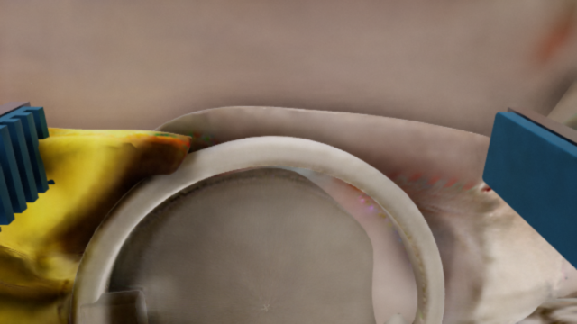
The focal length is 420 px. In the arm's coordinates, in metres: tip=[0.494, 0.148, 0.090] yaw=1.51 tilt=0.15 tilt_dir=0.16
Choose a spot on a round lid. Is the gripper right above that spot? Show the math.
Round lid: pixel (263, 252)
Going straight down, the gripper lands at: (271, 121)
Offset right in the picture ≈ -0.002 m
Offset up in the picture ≈ -0.035 m
Picture right, in the arm's axes = (cos(yaw), sin(yaw)) = (cos(1.51), sin(1.51)) = (0.061, 0.998)
Picture up, in the arm's axes = (-sin(yaw), cos(yaw)) = (-0.998, 0.061)
Move = offset right × picture right + offset up × picture up = -0.002 × (0.061, 0.998) + (-0.035) × (-0.998, 0.061) = (0.035, -0.004) m
New position = tip + move = (0.494, 0.148) + (0.035, -0.004) = (0.529, 0.144) m
Length of the move = √(0.035² + (-0.004)²) = 0.035 m
Lined up (within 0.02 m)? 0.035 ≥ 0.02, so no
